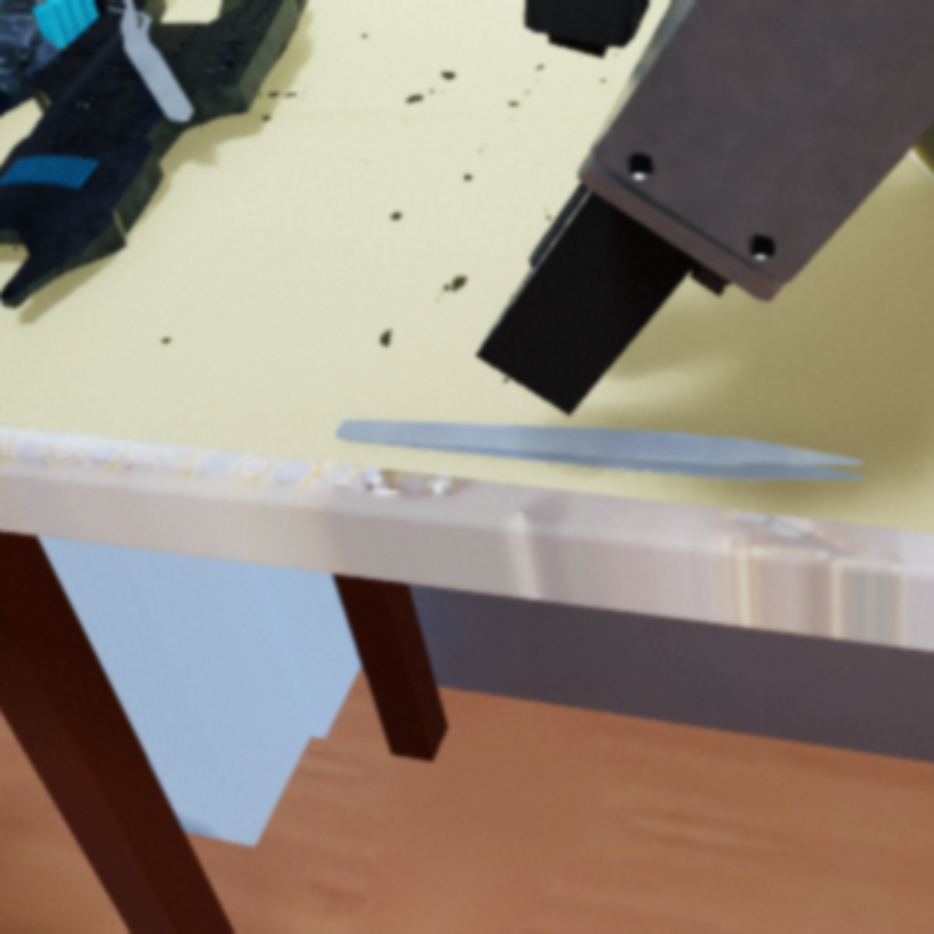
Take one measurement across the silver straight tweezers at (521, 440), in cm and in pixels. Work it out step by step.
True size ≈ 14.2 cm
Opposite edges: (338, 425), (814, 465)
Apparent size = √((814 - 338)² + (465 - 425)²) = 478 px
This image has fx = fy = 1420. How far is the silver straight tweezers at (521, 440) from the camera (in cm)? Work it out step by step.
Distance = focal length × true size / apparent size = 1420 × 14.2 / 478 = 42.2 cm
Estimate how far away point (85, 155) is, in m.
0.550
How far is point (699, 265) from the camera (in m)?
0.266
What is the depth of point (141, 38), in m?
0.591
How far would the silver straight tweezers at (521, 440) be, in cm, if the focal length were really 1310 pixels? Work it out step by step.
Distance = focal length × true size / apparent size = 1310 × 14.2 / 478 = 38.9 cm
